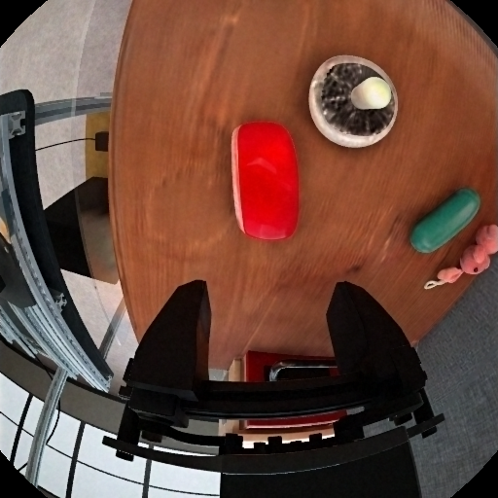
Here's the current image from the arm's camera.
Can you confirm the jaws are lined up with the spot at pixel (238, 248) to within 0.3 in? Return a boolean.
false
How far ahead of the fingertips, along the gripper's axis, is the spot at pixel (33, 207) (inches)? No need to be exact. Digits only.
3
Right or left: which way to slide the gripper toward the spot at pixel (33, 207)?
left
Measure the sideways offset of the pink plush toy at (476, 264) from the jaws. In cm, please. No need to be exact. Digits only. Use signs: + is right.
21
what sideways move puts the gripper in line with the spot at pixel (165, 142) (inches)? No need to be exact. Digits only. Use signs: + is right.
-2
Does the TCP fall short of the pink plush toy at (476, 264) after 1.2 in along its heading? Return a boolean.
true
